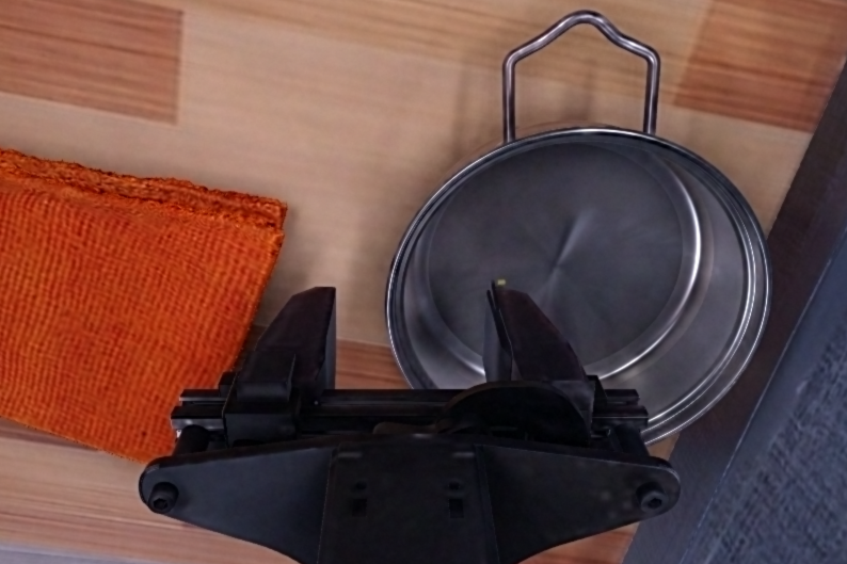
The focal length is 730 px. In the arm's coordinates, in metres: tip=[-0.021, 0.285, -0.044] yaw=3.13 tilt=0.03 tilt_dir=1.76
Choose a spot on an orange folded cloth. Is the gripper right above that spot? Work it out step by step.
Orange folded cloth: pixel (5, 289)
Going straight down, the gripper lands at: (409, 279)
Gap right in the picture ~ -0.119 m
Gap up in the picture ~ -0.001 m
Picture right, in the arm's axes = (cos(yaw), sin(yaw)) = (cos(3.13), sin(3.13)) = (-1.000, 0.012)
Picture up, in the arm's axes = (-sin(yaw), cos(yaw)) = (-0.012, -1.000)
Move = gap right * picture right + gap up * picture up = -0.119 * (-1.000, 0.012) + (-0.001) * (-0.012, -1.000) = (0.119, 0.000) m
Goal = tip + move = (-0.021, 0.285) + (0.119, 0.000) = (0.098, 0.285) m
Distance to move = sqrt(0.119**2 + 0.000**2) = 0.119 m
Lined up (within 0.02 m)? 0.119 >= 0.02, so no
